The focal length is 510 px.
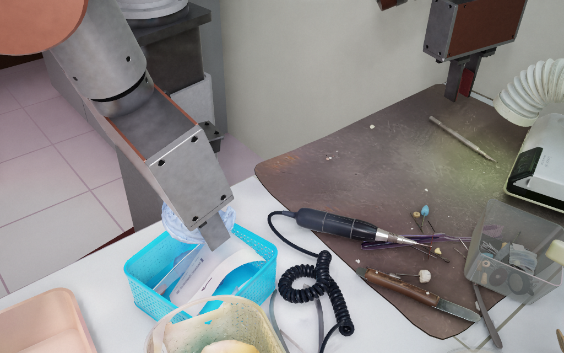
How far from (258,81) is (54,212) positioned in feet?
2.978

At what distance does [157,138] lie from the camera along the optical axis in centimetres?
34.0

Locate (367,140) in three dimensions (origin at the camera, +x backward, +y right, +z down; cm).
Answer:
(-86.8, 14.5, -6.1)

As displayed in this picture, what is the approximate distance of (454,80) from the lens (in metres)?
0.799

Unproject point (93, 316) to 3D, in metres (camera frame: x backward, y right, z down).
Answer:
(-0.587, -0.218, 0.161)

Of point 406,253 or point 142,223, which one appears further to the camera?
point 142,223

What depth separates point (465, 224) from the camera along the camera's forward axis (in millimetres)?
710

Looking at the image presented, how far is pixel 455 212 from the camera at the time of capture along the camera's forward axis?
729mm

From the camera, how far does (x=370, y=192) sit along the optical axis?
76.2 cm

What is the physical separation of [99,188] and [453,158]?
60.65 inches

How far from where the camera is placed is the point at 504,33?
767 millimetres

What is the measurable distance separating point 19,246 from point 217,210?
1621 mm

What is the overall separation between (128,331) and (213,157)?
30.9cm

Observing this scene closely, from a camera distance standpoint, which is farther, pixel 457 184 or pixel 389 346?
pixel 457 184

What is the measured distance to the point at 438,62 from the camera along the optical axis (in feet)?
2.429

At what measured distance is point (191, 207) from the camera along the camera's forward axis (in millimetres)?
375

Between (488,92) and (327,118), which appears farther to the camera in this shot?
(327,118)
